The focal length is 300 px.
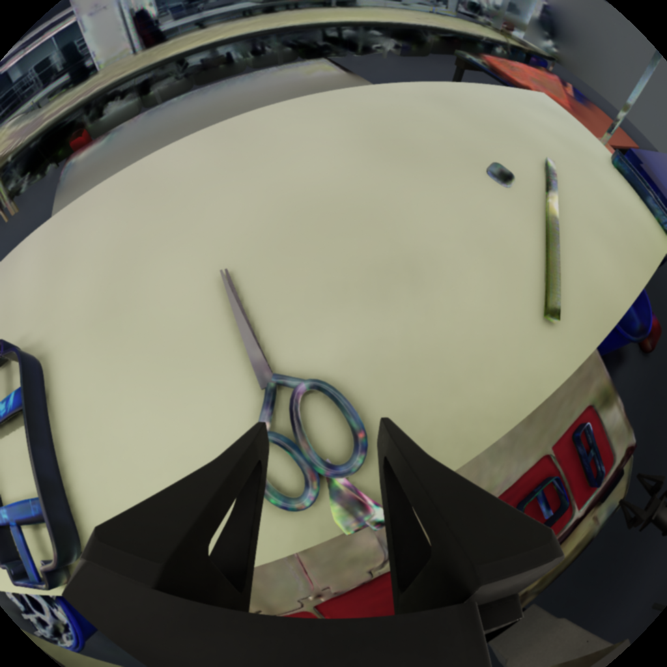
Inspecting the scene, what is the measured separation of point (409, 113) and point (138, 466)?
510 millimetres

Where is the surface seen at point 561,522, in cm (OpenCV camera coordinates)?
(54.9, 45.5, 45.9)

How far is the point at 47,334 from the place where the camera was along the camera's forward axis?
0.678ft

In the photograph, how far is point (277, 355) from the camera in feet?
0.688

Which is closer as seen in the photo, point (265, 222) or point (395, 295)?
point (395, 295)

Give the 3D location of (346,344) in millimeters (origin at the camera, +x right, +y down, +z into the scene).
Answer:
(9, 8, 214)

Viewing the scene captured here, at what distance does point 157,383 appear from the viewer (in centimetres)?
19.9

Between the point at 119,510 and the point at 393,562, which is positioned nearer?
the point at 393,562

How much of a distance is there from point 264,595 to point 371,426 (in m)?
0.521

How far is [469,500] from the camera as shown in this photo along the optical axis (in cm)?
5.0

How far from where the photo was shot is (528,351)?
0.217 m

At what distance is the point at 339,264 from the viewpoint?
23.7 centimetres

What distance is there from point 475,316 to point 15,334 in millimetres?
492

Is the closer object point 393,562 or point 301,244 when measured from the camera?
point 393,562

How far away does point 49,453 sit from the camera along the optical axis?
0.522 ft

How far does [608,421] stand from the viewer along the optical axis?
1.751 feet

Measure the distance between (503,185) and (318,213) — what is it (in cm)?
22.9
